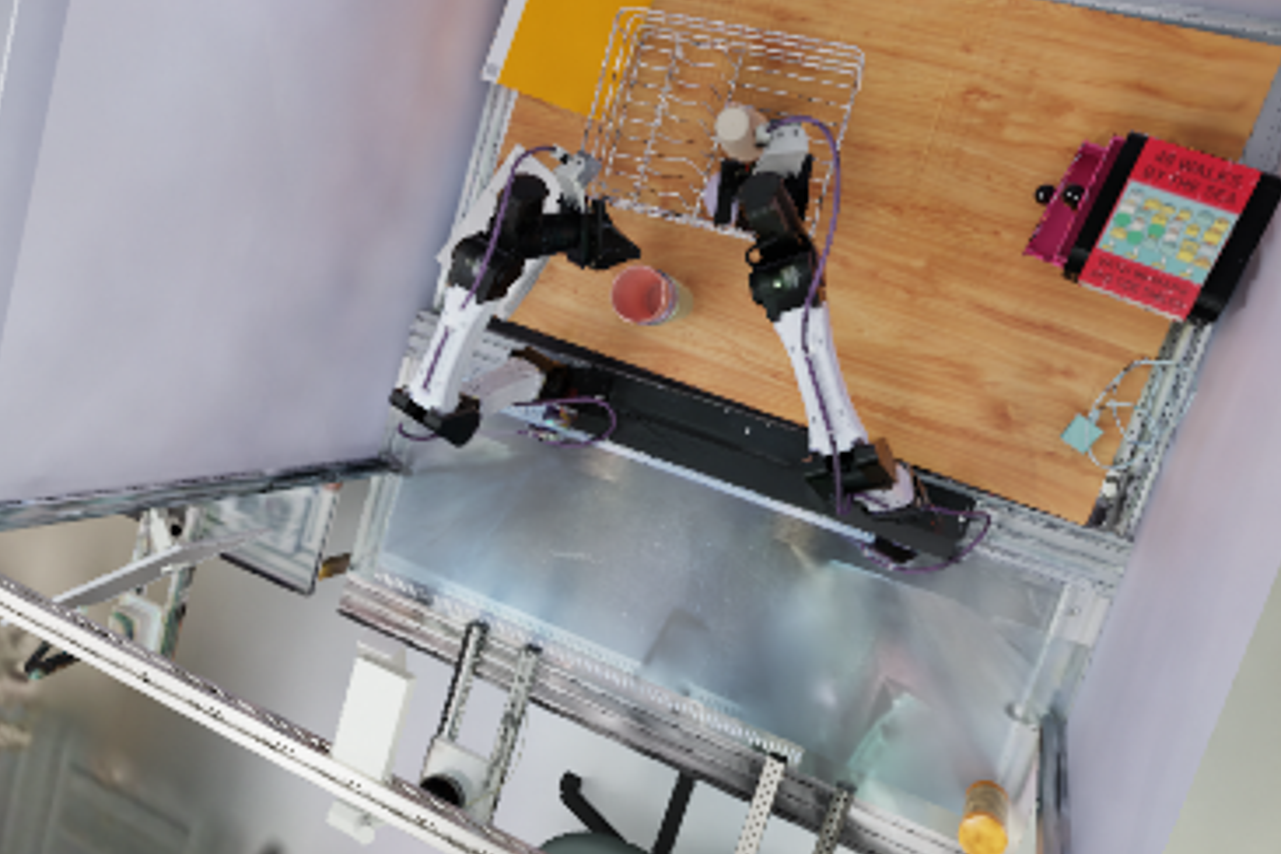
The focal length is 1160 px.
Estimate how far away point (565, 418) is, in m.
2.038
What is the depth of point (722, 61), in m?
1.898
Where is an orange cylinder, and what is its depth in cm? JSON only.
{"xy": [985, 820], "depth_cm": 162.4}
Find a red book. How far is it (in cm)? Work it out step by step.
Location: (1142, 246)
Edge pixels: (1131, 304), (1206, 154)
Span in pixels = √((1206 - 1131)² + (304 - 154)²) = 168 px
Real span ≈ 20.0 cm
Distance from the camera = focal length × real span / span in pixels = 1160 × 20.0 / 168 = 138.1 cm
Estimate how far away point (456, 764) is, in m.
2.104
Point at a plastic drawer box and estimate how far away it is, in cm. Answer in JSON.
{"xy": [1069, 250], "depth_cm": 157.8}
